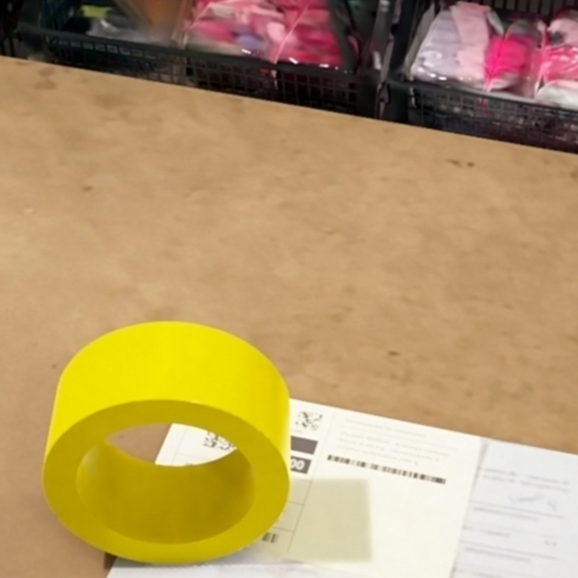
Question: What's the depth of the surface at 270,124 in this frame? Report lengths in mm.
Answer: ~920 mm

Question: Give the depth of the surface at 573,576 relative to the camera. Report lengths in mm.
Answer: ~620 mm

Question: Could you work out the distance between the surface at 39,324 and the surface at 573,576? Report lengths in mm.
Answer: ~324 mm

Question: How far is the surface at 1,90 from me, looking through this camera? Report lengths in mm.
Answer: ~954 mm

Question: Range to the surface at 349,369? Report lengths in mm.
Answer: ~733 mm

